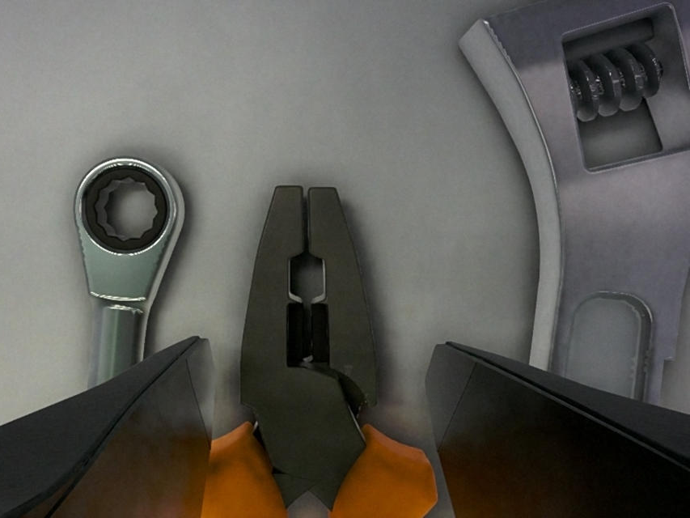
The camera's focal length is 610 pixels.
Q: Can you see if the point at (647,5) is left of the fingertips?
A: No
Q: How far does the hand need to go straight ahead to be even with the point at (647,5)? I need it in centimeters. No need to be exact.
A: About 4 cm.
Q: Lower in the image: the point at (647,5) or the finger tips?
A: In the image, the finger tips appear lower than the point at (647,5).
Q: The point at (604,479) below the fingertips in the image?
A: Yes.
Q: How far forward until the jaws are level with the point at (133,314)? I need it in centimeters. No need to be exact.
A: Approximately 1 cm.
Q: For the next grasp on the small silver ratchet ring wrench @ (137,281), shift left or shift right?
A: It's left for the small silver ratchet ring wrench @ (137,281).
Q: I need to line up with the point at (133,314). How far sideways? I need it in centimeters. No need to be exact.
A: Approximately 3 cm to the left.
